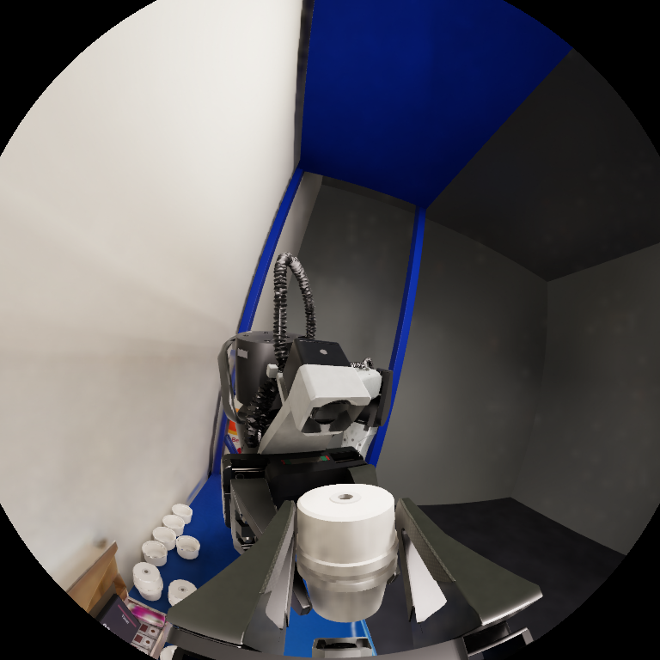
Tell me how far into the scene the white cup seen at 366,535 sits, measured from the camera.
approx. 0.078 metres
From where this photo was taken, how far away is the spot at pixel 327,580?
approx. 0.072 metres
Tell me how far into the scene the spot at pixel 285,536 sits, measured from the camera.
approx. 0.071 metres
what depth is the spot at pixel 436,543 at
approx. 0.061 metres
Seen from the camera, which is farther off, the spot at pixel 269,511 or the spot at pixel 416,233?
the spot at pixel 416,233
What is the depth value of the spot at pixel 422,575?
approx. 0.068 metres
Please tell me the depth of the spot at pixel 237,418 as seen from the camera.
approx. 0.190 metres
